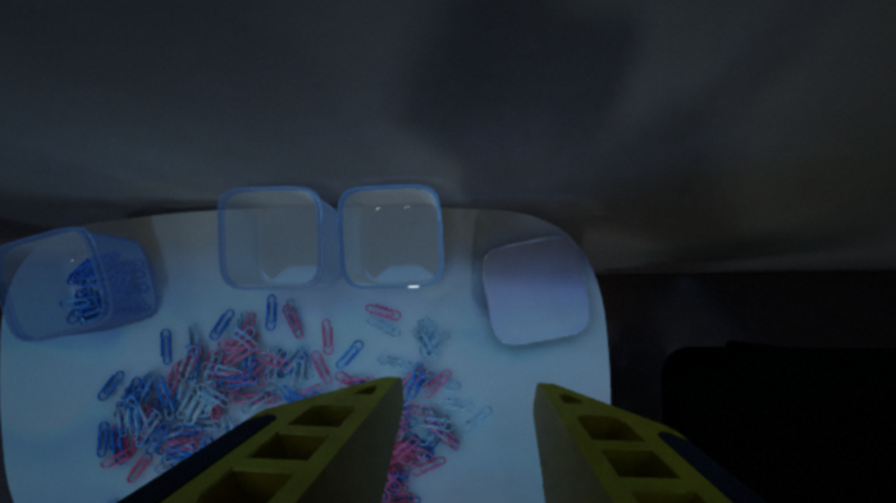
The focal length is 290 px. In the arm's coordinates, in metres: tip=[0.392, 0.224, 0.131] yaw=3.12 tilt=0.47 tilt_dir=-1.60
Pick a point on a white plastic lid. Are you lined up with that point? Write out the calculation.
White plastic lid: pixel (534, 286)
Where the gripper would land: (471, 331)
Error right in the image ≈ 0.048 m
Error up in the image ≈ 0.040 m
Image right, in the arm's axes = (cos(yaw), sin(yaw)) = (cos(3.12), sin(3.12)) = (-1.000, 0.022)
Image up, in the arm's axes = (-sin(yaw), cos(yaw)) = (-0.022, -1.000)
Move = error right × image right + error up × image up = 0.048 × (-1.000, 0.022) + 0.040 × (-0.022, -1.000) = (-0.049, -0.039) m
New position = tip + move = (0.392, 0.224) + (-0.049, -0.039) = (0.343, 0.185) m
Length of the move = √((-0.049)² + (-0.039)²) = 0.063 m
Lined up (within 0.02 m)? 0.063 ≥ 0.02, so no
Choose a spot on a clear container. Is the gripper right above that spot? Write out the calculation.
Clear container: pixel (36, 315)
Where the gripper would land: (471, 331)
Error right in the image ≈ -0.338 m
Error up in the image ≈ 0.002 m
Image right, in the arm's axes = (cos(yaw), sin(yaw)) = (cos(3.12), sin(3.12)) = (-1.000, 0.022)
Image up, in the arm's axes = (-sin(yaw), cos(yaw)) = (-0.022, -1.000)
Move = error right × image right + error up × image up = -0.338 × (-1.000, 0.022) + 0.002 × (-0.022, -1.000) = (0.338, -0.009) m
New position = tip + move = (0.392, 0.224) + (0.338, -0.009) = (0.730, 0.215) m
Length of the move = √(0.338² + (-0.009)²) = 0.338 m
Lined up (within 0.02 m)? 0.338 ≥ 0.02, so no
